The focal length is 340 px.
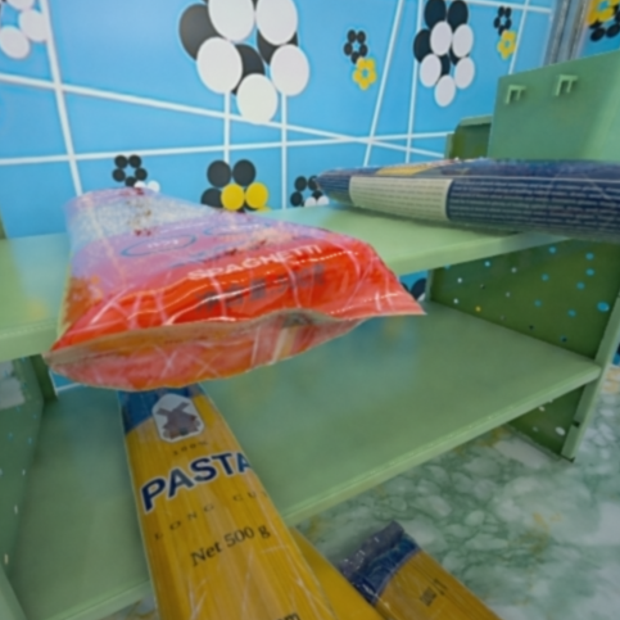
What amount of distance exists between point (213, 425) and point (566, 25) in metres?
0.797

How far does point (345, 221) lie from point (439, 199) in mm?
65

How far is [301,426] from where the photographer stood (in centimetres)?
28.3

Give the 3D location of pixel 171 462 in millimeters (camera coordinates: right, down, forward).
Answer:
(-88, 91, 199)

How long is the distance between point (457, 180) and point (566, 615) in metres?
0.329

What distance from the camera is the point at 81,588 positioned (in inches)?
6.34

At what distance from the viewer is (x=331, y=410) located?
30.5 cm

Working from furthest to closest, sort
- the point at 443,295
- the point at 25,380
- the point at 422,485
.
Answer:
the point at 443,295 → the point at 422,485 → the point at 25,380

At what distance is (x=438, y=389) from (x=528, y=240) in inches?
5.97

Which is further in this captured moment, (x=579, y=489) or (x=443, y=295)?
(x=443, y=295)

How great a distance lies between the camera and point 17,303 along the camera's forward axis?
0.114 meters

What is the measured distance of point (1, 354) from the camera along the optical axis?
3.78 inches

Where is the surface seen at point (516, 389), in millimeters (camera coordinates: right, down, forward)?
(169, 67, 352)

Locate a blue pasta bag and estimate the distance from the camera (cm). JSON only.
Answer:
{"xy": [602, 200], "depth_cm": 19.0}

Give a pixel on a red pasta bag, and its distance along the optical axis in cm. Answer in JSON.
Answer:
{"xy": [173, 256], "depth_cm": 7.6}

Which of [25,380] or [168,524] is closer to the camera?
[168,524]

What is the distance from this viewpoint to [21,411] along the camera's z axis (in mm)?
215

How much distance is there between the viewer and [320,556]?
29.2 centimetres

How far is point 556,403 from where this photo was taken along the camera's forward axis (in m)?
0.451
